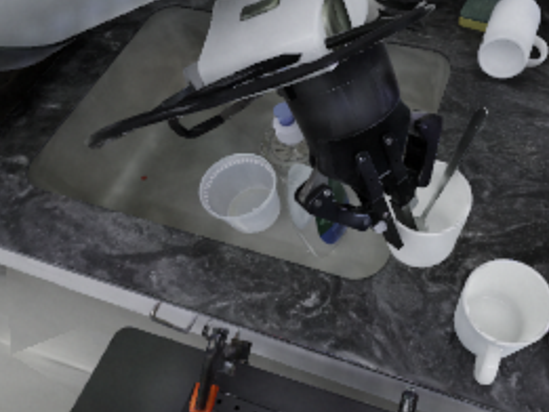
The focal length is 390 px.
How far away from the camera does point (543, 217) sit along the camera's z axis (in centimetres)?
39.5

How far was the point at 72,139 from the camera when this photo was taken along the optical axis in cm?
72.0

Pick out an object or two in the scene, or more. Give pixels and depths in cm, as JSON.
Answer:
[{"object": "clear plastic tub", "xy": [240, 175], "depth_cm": 69.7}, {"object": "white mug", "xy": [501, 51], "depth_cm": 48.3}]

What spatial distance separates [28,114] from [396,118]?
2.049 feet

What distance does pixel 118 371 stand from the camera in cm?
60.1

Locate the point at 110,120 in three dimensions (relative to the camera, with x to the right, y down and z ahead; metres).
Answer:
(-0.237, -0.129, 0.767)

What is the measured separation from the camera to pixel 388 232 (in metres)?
0.321

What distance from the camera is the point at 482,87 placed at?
515mm

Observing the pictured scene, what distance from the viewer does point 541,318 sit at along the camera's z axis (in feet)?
0.941

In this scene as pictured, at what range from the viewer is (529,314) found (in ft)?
1.049

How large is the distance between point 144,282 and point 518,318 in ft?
1.399

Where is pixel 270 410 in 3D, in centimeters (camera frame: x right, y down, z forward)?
(0.8, 26.4, 49.1)

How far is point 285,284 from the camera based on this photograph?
0.456m
